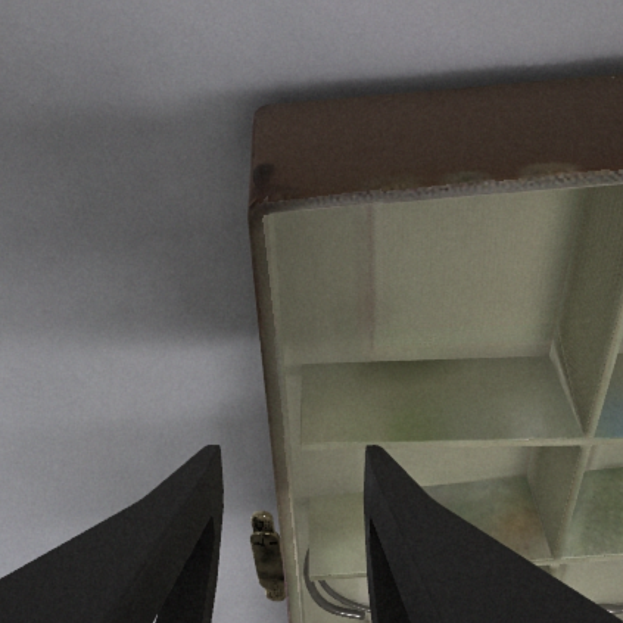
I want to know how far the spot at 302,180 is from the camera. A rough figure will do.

Around 0.15 m.

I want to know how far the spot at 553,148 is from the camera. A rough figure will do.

Around 0.15 m.

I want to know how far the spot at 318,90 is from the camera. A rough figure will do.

Around 0.19 m.

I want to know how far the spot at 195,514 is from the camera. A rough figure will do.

Around 0.12 m.

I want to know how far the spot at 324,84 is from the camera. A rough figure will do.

Around 0.19 m.

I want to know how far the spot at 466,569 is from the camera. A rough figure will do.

Around 0.09 m.

